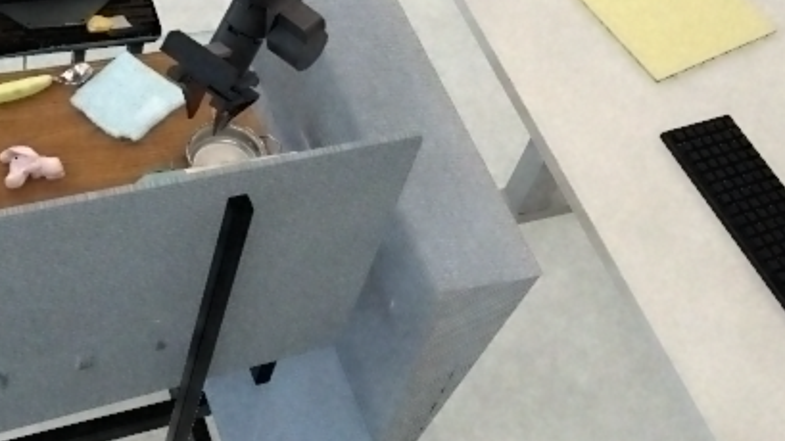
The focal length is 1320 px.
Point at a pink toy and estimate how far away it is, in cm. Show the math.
Position in the image: (48, 167)
Endpoints: (10, 168), (57, 158)
Apparent size = sqrt((57 - 10)^2 + (168 - 158)^2) = 48 px
Real size ≈ 5.6 cm
Distance from the camera = focal length * real size / apparent size = 1320 * 5.6 / 48 = 154.0 cm
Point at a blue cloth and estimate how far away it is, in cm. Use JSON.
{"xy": [110, 106], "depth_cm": 169.2}
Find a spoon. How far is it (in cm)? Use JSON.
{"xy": [23, 87], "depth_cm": 166.8}
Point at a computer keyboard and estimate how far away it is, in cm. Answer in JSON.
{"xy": [724, 177], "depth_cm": 186.3}
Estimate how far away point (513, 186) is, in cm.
264.2
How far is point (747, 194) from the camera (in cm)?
184.9
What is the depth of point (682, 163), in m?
1.877
